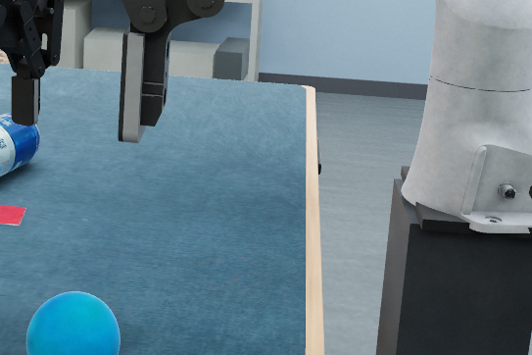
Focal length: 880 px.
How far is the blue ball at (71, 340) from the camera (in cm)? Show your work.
Actual size ≈ 6.4 cm
Endpoints: (26, 340), (120, 340)
Size in the image = 120 − 26 = 94 px
Distance from the camera = focal length × actual size ÷ size in the image = 880 × 6.4 ÷ 94 = 59.9 cm
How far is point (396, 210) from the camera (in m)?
1.035
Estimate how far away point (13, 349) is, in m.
0.658
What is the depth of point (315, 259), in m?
0.835
